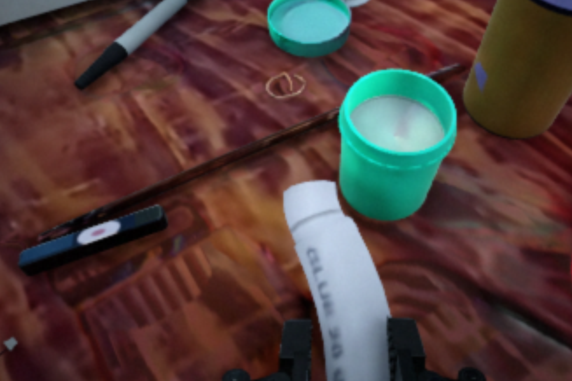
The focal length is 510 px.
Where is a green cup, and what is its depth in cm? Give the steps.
Location: (420, 121)
Edges: (397, 69), (397, 219)
Size in pixels = 219 - 69 = 150 px
Physical size ≈ 8.9 cm
Depth = focal length · physical size / size in pixels = 510 · 8.9 / 150 = 30.3 cm
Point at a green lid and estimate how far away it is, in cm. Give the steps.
Location: (322, 16)
Edges: (268, 22), (351, 22)
Size in pixels = 351 - 268 = 83 px
Physical size ≈ 6.7 cm
Depth = focal length · physical size / size in pixels = 510 · 6.7 / 83 = 41.2 cm
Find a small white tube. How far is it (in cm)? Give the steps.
Location: (350, 306)
Edges: (311, 295), (379, 278)
Size in pixels = √((379 - 311)² + (295 - 278)²) = 70 px
Physical size ≈ 2.4 cm
Depth = focal length · physical size / size in pixels = 510 · 2.4 / 70 = 17.5 cm
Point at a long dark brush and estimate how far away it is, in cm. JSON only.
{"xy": [70, 229], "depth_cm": 29.2}
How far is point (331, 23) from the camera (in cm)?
40.6
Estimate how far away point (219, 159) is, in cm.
32.3
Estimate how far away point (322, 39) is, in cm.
39.5
